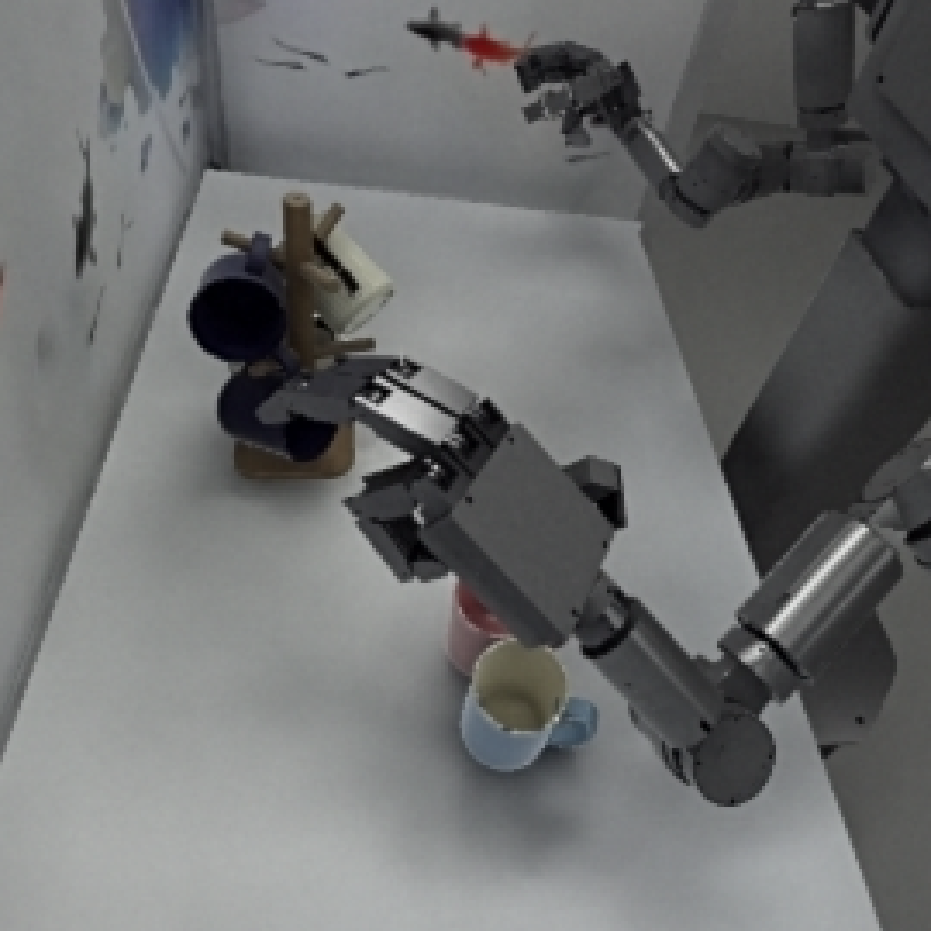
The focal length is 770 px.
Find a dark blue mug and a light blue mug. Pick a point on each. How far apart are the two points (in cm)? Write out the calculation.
Dark blue mug: at (239, 308), depth ≈ 75.5 cm
Light blue mug: at (494, 729), depth ≈ 60.9 cm
Offset in the image plane ≈ 43.4 cm
Depth offset = 75.5 − 60.9 = 14.6 cm
Distance = √(offset in the image plane² + depth offset²) = √(43.4² + 14.6²) = 45.8 cm
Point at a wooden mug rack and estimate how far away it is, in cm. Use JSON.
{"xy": [305, 277], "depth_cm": 69.1}
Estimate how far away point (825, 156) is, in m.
1.049
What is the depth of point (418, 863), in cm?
60.9
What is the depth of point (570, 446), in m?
0.953
